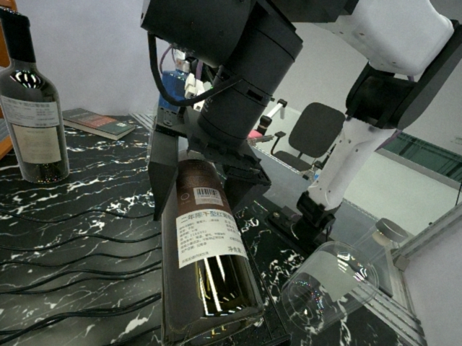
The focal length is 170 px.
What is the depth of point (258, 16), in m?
0.125
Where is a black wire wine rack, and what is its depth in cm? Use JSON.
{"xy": [22, 332], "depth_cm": 13.4}
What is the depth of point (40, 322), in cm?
13.6
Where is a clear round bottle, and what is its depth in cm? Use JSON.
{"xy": [318, 292], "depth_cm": 26.9}
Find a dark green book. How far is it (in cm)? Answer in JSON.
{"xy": [81, 120], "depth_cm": 58.4}
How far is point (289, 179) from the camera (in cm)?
82.4
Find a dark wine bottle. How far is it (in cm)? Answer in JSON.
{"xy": [49, 156], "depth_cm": 34.7}
